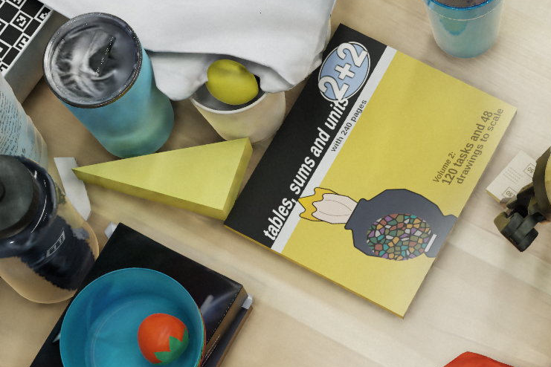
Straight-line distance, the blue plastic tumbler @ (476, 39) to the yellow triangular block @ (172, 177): 1ft.
